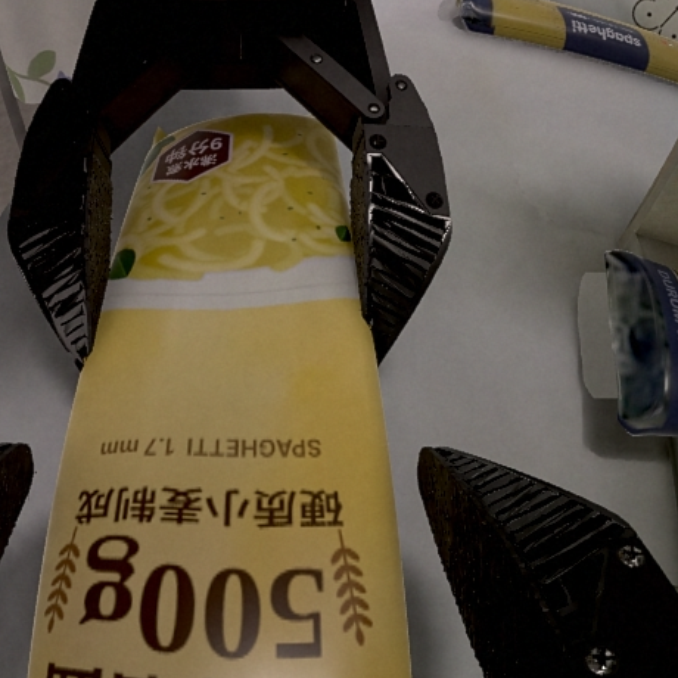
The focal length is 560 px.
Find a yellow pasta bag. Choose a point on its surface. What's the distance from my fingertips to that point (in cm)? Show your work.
Where the fingertips would meet: pixel (225, 423), depth ≈ 14.5 cm
Yellow pasta bag: pixel (154, 633), depth ≈ 10.0 cm
Forward = object depth − fingertip depth = 10.0 − 14.5 = -4.5 cm
Right of the fingertips ≈ -1.2 cm
Down from the fingertips ≈ 3.6 cm
Straight-line distance = √(forward² + right² + down²) = √((-4.5)² + (-1.2)² + 3.6²) = 5.9 cm
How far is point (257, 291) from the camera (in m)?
0.16
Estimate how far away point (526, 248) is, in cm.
25.6
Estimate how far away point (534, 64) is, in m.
0.39
